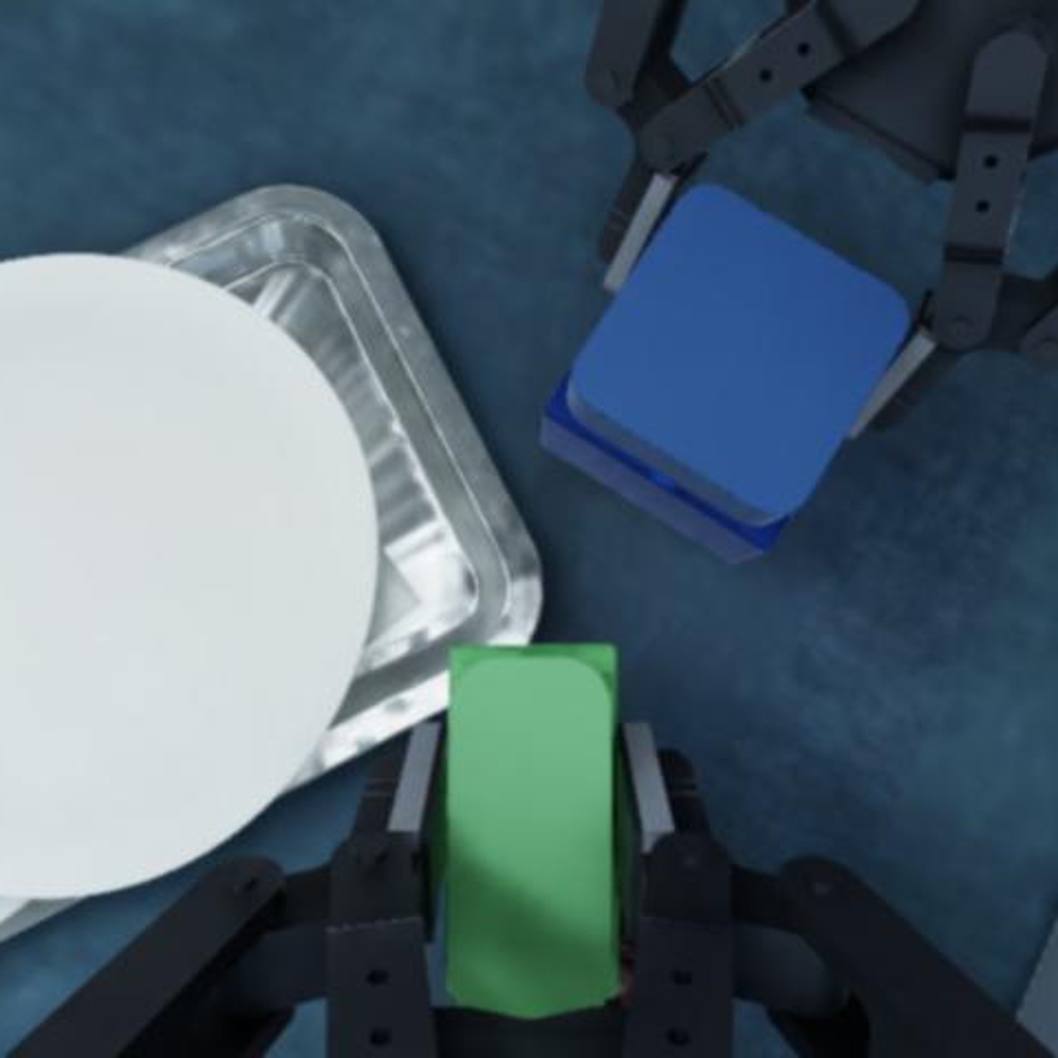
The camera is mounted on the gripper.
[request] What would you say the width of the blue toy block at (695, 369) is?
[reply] Looks like 0.060 m.
